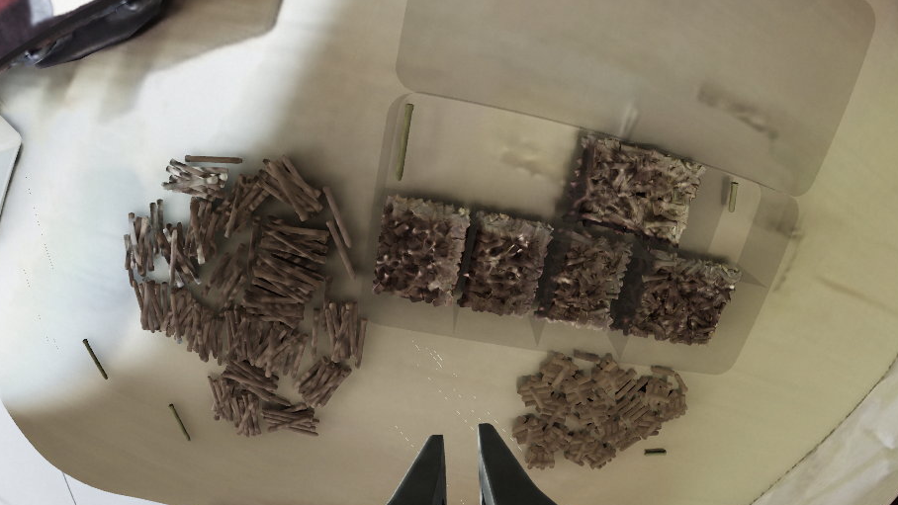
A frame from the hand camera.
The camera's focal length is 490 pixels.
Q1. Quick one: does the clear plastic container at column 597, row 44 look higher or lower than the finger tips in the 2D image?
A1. Higher.

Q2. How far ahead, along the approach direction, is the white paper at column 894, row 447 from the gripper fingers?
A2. Roughly 0.051m.

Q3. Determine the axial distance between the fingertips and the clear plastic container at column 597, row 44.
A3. Roughly 0.029m.

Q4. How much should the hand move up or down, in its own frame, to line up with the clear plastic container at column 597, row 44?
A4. Up: 0.090m.

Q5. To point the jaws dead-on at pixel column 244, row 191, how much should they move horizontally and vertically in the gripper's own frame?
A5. Left: 0.063m, up: 0.052m.

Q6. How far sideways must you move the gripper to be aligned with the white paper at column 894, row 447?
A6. Right: 0.265m.

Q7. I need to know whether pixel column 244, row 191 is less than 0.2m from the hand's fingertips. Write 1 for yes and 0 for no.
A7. 1

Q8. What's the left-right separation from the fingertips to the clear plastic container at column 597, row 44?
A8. Right: 0.033m.

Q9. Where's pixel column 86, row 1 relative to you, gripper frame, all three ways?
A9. Left: 0.098m, up: 0.114m, forward: 0.026m.

